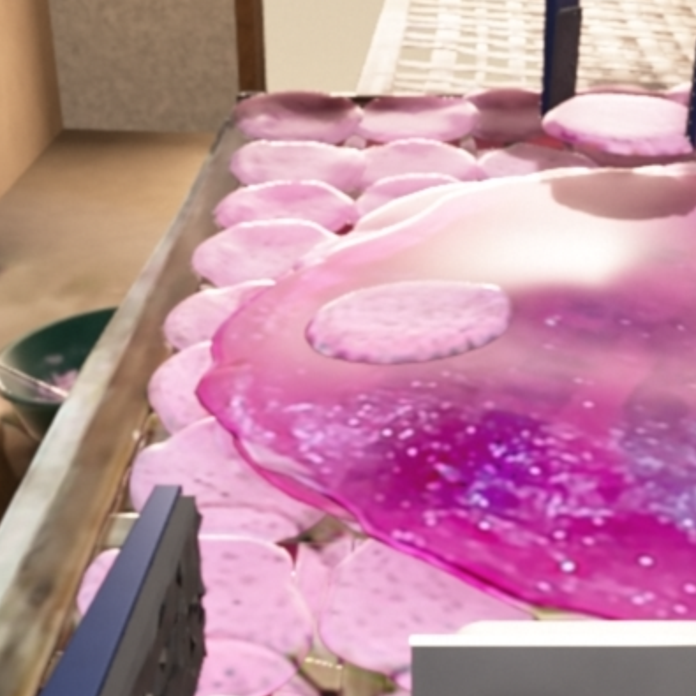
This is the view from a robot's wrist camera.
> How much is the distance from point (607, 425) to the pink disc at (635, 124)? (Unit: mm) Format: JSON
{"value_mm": 201}
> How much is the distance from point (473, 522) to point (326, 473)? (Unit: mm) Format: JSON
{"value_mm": 55}
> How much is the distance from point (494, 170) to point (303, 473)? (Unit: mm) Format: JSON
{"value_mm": 360}
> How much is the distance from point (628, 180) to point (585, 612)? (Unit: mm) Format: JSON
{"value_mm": 344}
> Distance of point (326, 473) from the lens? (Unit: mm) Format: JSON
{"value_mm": 442}
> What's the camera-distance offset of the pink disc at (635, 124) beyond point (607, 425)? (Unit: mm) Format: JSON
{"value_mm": 146}
